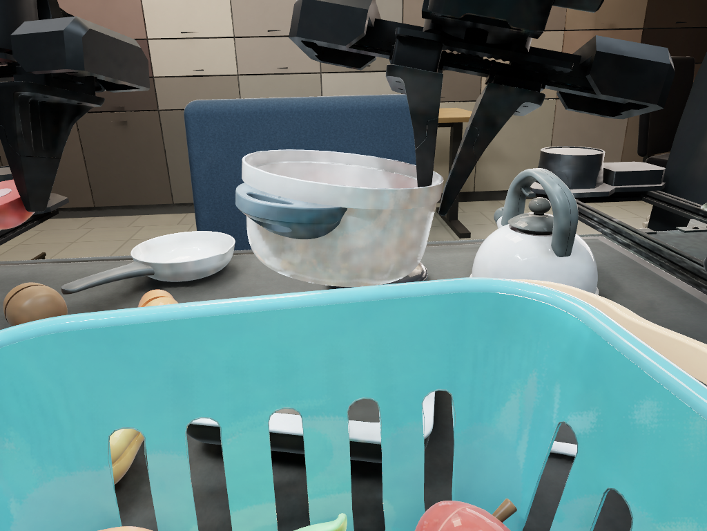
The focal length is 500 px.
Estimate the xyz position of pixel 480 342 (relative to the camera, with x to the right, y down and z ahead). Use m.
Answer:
(0.054, 0.033, 0.214)

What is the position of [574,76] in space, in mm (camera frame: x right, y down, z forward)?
(114, -98, 258)

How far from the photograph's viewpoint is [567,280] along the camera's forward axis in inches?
17.88

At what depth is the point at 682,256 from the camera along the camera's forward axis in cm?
55.8

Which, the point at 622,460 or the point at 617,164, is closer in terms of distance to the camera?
the point at 622,460

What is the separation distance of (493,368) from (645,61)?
6.20 inches

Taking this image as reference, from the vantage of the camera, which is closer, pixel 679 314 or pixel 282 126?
pixel 679 314

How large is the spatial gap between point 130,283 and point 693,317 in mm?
574

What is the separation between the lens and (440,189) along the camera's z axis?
0.904 feet

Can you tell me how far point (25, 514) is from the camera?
18.4 centimetres

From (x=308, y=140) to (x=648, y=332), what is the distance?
95.8cm

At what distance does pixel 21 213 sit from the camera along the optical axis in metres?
0.303

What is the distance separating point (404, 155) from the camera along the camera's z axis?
42.71 inches

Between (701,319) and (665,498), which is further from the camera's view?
(701,319)

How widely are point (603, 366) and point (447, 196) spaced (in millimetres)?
133

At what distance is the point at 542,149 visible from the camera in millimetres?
872

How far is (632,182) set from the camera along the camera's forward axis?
33.14 inches
